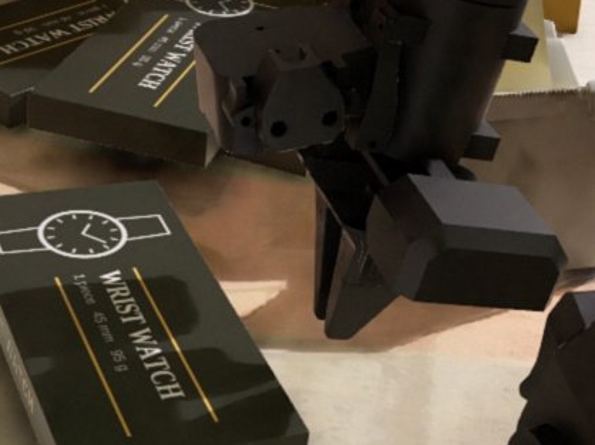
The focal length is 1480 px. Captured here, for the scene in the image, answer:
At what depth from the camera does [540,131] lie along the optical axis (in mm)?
666

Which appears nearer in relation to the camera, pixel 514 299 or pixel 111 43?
pixel 514 299

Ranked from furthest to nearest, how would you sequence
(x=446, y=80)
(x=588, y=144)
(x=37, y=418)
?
(x=588, y=144) → (x=37, y=418) → (x=446, y=80)

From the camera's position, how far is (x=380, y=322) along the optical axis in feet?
2.212

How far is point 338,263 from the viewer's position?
57.4cm

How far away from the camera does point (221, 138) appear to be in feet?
1.713

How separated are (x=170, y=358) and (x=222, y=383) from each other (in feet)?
0.084

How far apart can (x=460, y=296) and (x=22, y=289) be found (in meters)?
0.224

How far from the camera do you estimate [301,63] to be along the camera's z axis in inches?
19.27

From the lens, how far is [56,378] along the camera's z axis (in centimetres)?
58.5

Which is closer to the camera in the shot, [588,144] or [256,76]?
[256,76]

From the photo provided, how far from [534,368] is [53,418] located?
0.217 metres

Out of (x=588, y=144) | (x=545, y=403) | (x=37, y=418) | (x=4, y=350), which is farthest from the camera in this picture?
(x=588, y=144)

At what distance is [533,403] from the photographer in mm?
418

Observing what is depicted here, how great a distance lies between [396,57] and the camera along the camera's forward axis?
516 millimetres

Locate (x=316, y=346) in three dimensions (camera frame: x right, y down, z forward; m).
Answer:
(0.009, 0.055, 0.660)

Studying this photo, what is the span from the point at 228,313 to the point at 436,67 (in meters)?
0.169

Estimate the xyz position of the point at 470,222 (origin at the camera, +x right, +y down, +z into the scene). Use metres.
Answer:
(0.057, 0.000, 0.486)

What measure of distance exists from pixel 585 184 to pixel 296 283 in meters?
0.143

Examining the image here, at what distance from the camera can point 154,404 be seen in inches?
22.78

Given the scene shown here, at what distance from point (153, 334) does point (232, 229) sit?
14.0 cm

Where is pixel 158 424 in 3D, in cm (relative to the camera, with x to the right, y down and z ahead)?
(-5.3, 7.8, 56.9)

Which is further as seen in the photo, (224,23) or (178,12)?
(178,12)
